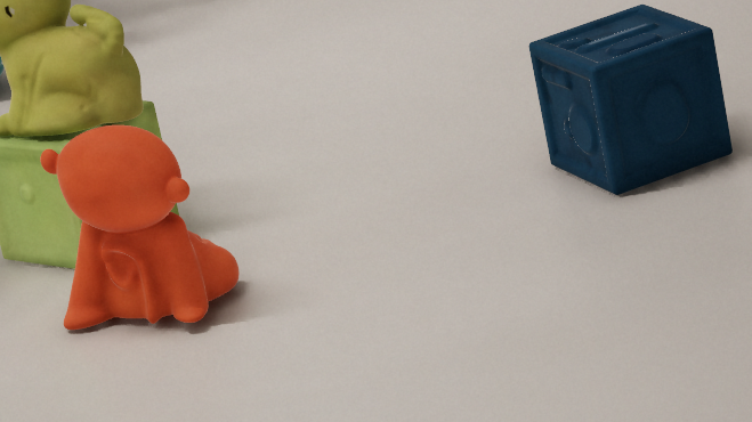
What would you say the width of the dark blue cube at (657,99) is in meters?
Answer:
Roughly 0.07 m.
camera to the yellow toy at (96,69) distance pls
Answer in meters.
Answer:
1.28 m.
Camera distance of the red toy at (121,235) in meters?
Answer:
The red toy at (121,235) sits about 1.21 m away.
